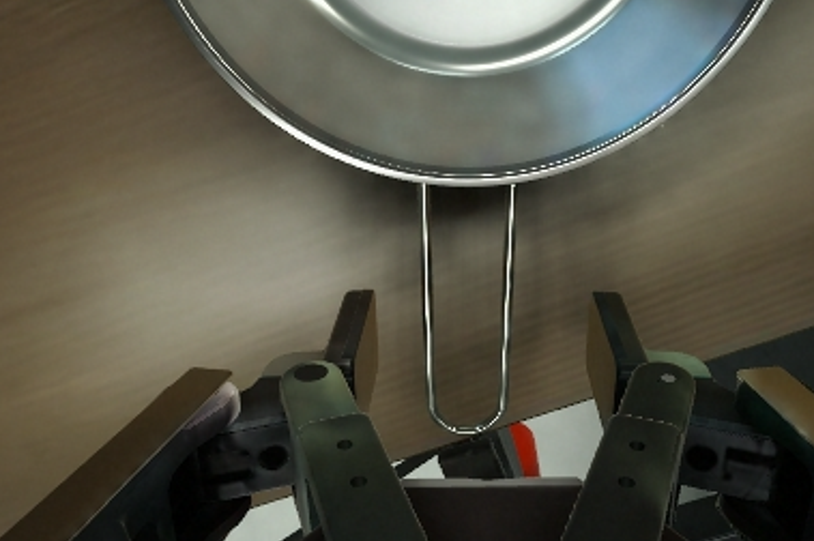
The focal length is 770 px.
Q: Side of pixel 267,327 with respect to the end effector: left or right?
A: Left.
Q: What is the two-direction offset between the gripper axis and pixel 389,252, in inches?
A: 1.0 inches to the left / 0.5 inches up.
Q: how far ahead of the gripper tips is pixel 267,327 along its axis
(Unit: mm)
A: 17 millimetres.
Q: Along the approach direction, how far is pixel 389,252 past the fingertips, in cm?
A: 1.7 centimetres.
